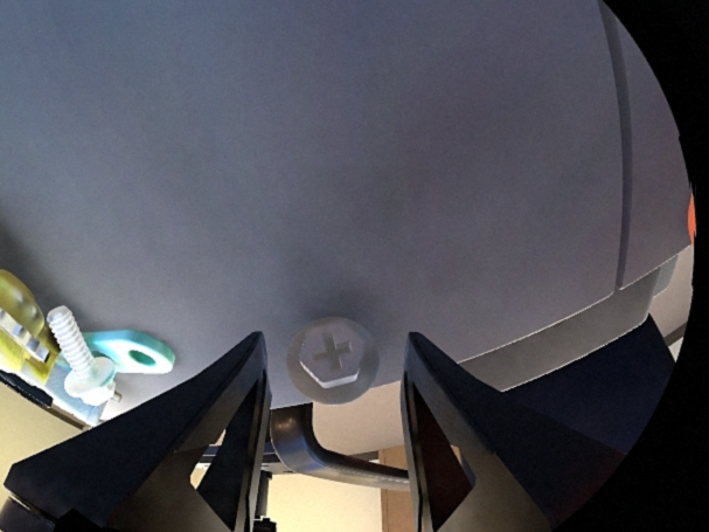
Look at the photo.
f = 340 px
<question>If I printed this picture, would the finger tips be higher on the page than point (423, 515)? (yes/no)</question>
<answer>yes</answer>
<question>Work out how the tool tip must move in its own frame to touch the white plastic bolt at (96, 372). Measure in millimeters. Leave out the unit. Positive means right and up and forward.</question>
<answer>[-125, -49, 17]</answer>
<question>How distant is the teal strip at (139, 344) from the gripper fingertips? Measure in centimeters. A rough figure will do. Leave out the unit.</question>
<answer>10</answer>
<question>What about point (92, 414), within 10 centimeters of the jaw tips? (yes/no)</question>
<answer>no</answer>
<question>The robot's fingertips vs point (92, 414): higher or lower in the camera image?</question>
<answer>higher</answer>
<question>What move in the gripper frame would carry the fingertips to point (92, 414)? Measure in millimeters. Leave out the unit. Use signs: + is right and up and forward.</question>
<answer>[-157, -98, 18]</answer>
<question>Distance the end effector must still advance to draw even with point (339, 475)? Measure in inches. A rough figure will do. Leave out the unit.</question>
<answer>3</answer>
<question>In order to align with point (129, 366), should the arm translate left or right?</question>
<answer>left</answer>
